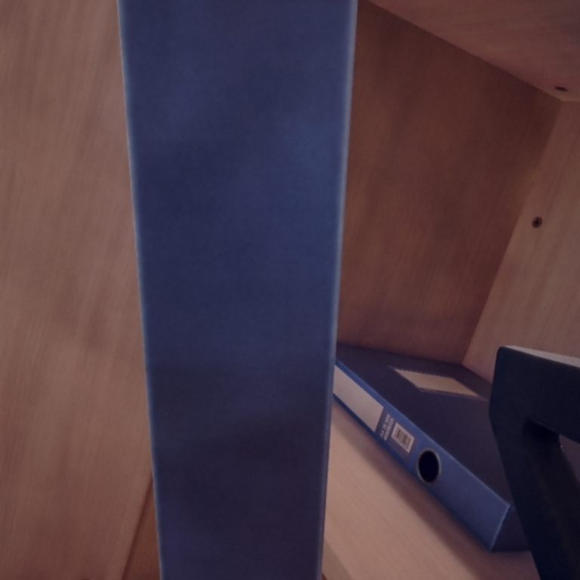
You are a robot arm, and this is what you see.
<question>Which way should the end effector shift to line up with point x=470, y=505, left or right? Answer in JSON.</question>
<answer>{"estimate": "right"}</answer>
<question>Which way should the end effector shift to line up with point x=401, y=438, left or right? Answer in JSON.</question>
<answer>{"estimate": "right"}</answer>
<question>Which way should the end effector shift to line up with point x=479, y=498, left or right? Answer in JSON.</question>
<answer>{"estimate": "right"}</answer>
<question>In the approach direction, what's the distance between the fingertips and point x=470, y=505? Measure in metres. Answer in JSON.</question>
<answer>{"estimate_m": 0.250}</answer>
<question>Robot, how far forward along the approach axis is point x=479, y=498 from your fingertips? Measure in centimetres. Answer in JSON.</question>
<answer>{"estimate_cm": 24.7}</answer>
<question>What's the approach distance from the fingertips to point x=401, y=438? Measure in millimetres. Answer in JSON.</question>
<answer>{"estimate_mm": 333}</answer>
